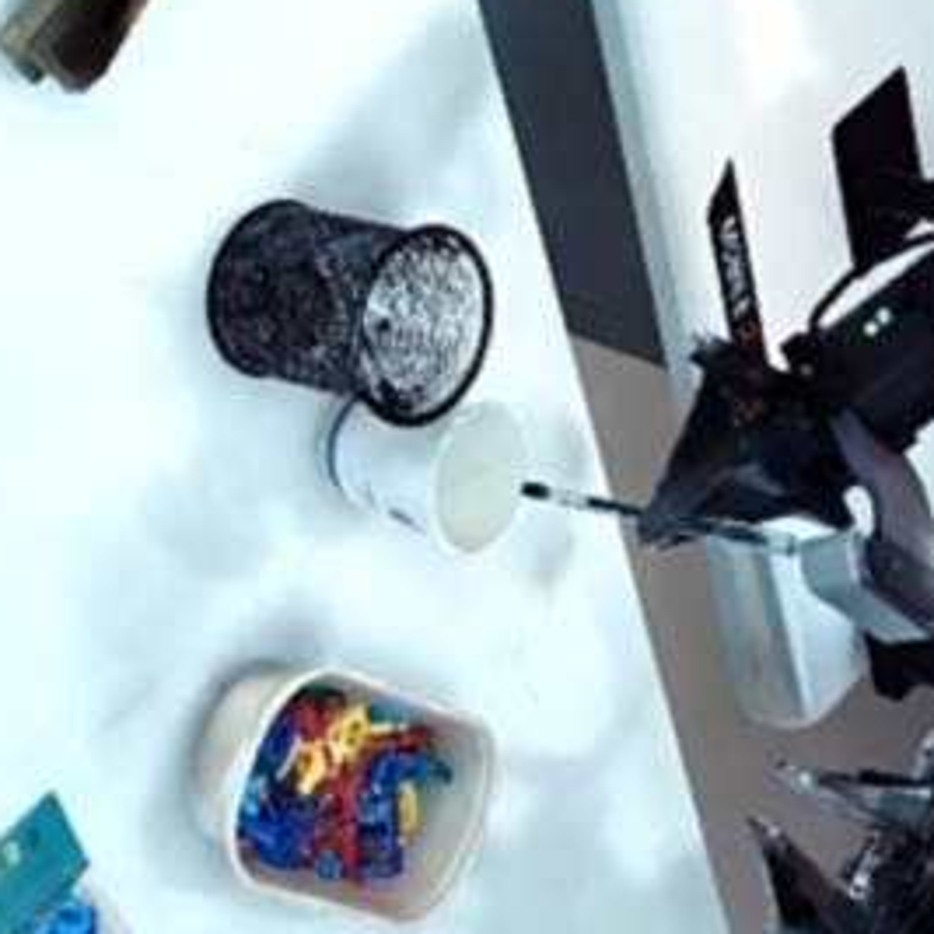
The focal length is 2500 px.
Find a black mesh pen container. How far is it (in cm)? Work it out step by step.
Pixel: (260, 313)
Opposite edges: (213, 256), (488, 348)
Size in the image = √((488 − 213)² + (348 − 256)²) = 290 px
True size ≈ 12.9 cm
Depth = focal length × true size / size in the image = 2500 × 12.9 / 290 = 111.2 cm
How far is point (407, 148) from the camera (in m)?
1.195
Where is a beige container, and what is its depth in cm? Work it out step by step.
Pixel: (467, 813)
Opposite edges: (298, 902), (384, 681)
Size in the image = √((384 − 298)² + (902 − 681)²) = 237 px
True size ≈ 11.0 cm
Depth = focal length × true size / size in the image = 2500 × 11.0 / 237 = 116.0 cm
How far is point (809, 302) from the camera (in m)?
1.494
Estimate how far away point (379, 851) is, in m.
1.252
